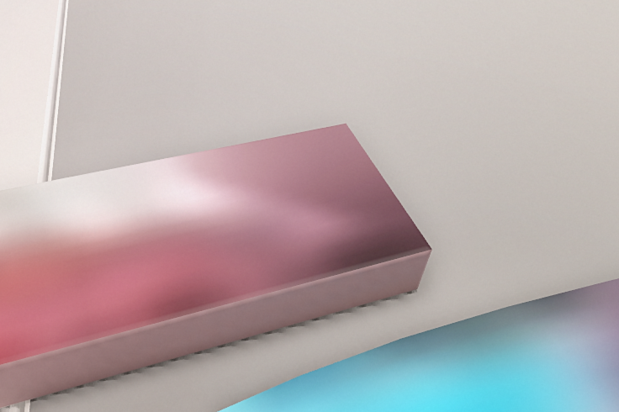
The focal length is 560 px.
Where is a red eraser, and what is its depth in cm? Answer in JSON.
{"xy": [55, 287], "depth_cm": 10.1}
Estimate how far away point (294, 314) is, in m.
0.109
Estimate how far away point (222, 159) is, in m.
0.127
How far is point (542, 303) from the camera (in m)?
0.113
